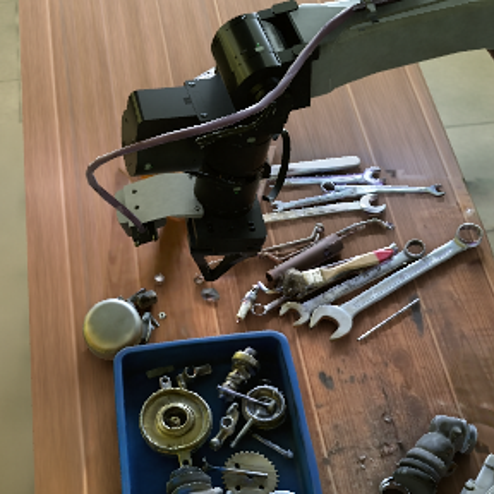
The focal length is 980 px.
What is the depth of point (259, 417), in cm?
101.6
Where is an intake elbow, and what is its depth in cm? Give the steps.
Pixel: (415, 469)
Endpoints: (413, 448), (447, 476)
Size in pixels = sqrt((447 - 413)^2 + (476 - 448)^2) = 44 px
Actual size: about 4.2 cm
Depth = focal length * actual size / size in pixels = 980 * 4.2 / 44 = 93.5 cm
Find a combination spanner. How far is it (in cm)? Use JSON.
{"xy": [297, 213], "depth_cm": 118.8}
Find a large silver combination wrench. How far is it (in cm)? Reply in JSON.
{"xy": [366, 299], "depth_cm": 110.0}
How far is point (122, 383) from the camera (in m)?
1.026
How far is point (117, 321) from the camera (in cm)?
107.3
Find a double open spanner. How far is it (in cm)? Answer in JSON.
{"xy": [355, 179], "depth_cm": 121.7}
